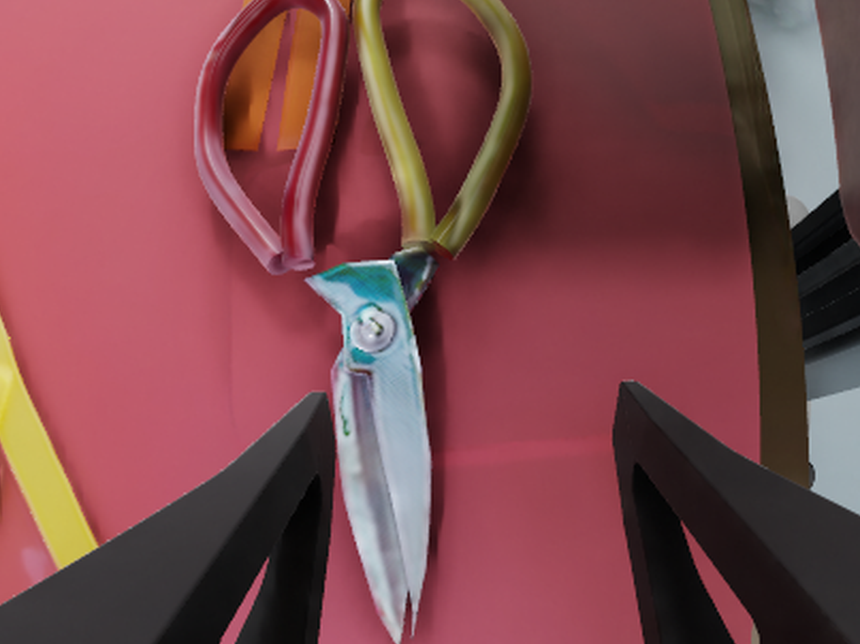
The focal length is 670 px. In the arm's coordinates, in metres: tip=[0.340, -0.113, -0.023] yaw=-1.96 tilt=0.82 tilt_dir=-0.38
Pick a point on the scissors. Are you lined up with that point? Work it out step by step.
Scissors: pixel (391, 461)
Where the gripper would land if lowered straight down: (473, 433)
Offset right in the picture ≈ -0.022 m
Offset up in the picture ≈ -0.008 m
Picture right, in the arm's axes = (cos(yaw), sin(yaw)) = (cos(-1.96), sin(-1.96)) = (-0.379, -0.925)
Picture up, in the arm's axes = (-sin(yaw), cos(yaw)) = (0.925, -0.379)
Move = offset right · picture right + offset up · picture up = -0.022 · (-0.379, -0.925) + (-0.008) · (0.925, -0.379) = (0.001, 0.023) m
New position = tip + move = (0.340, -0.113) + (0.001, 0.023) = (0.341, -0.090) m
Distance to move = √(0.001² + 0.023²) = 0.023 m
Lined up (within 0.02 m)? 0.023 ≥ 0.02, so no
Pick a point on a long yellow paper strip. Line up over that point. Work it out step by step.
Long yellow paper strip: pixel (18, 412)
Where the gripper would land if lowered straight down: (473, 433)
Offset right in the picture ≈ -0.147 m
Offset up in the picture ≈ 0.002 m
Picture right, in the arm's axes = (cos(yaw), sin(yaw)) = (cos(-1.96), sin(-1.96)) = (-0.379, -0.925)
Picture up, in the arm's axes = (-sin(yaw), cos(yaw)) = (0.925, -0.379)
Move = offset right · picture right + offset up · picture up = -0.147 · (-0.379, -0.925) + 0.002 · (0.925, -0.379) = (0.058, 0.135) m
New position = tip + move = (0.340, -0.113) + (0.058, 0.135) = (0.398, 0.022) m
Distance to move = √(0.058² + 0.135²) = 0.147 m
Already lined up (within 0.02 m)? 0.147 ≥ 0.02, so no
